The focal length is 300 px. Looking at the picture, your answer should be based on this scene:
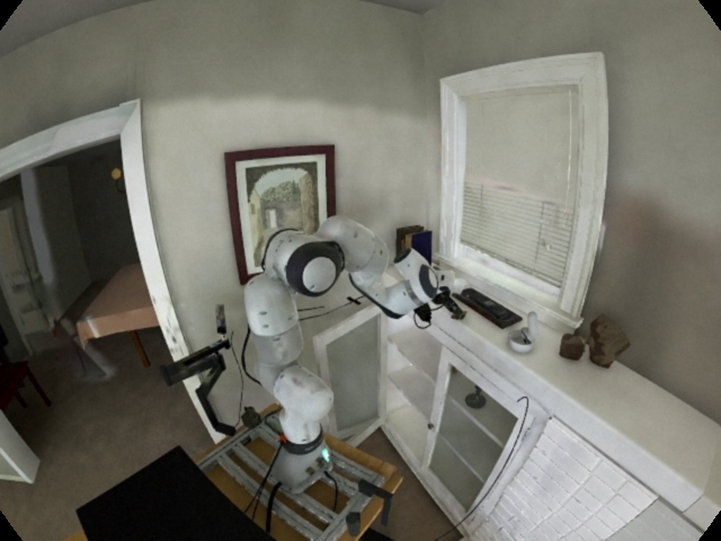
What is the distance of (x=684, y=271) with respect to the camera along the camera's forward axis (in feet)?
1.516

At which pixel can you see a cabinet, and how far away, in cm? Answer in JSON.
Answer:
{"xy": [469, 454], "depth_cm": 108.1}

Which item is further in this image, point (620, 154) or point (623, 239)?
point (623, 239)

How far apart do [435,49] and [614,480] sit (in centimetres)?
180.8

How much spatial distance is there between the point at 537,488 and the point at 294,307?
991 mm

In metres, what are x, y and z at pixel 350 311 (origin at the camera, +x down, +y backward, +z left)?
(0.215, -1.547, 0.050)

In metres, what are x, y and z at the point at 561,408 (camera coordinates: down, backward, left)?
(0.383, -0.634, -0.558)

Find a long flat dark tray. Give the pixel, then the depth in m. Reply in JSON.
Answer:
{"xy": [503, 325], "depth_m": 0.955}

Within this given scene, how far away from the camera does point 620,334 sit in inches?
24.73

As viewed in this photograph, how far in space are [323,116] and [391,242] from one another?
0.705 meters

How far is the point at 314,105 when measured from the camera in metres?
1.121

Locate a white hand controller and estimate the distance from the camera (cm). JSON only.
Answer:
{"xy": [530, 336], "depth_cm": 81.3}

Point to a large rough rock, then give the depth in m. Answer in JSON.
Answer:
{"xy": [611, 343], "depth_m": 0.651}

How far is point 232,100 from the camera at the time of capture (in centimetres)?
97.1

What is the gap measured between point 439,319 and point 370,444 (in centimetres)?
122.2

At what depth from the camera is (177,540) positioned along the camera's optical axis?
0.382 m

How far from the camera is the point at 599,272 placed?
73.7 centimetres

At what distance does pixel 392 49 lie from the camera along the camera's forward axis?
3.800 ft

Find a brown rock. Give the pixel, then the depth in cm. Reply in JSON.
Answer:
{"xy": [570, 343], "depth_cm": 74.2}

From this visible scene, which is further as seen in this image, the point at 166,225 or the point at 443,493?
the point at 443,493

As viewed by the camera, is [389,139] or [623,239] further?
[389,139]

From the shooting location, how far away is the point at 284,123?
109.6cm
